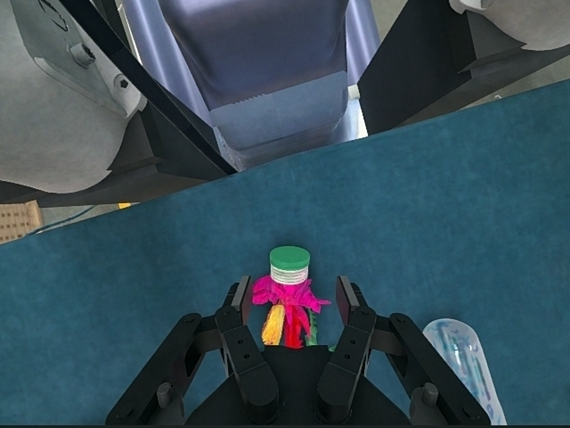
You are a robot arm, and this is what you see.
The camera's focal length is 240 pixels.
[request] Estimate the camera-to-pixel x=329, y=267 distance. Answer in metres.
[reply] 0.274
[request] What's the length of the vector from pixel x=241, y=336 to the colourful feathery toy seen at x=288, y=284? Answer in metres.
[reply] 0.129
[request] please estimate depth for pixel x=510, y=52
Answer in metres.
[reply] 0.236
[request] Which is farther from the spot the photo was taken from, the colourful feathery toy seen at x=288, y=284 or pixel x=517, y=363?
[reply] pixel x=517, y=363
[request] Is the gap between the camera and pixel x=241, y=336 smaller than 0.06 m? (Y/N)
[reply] N.
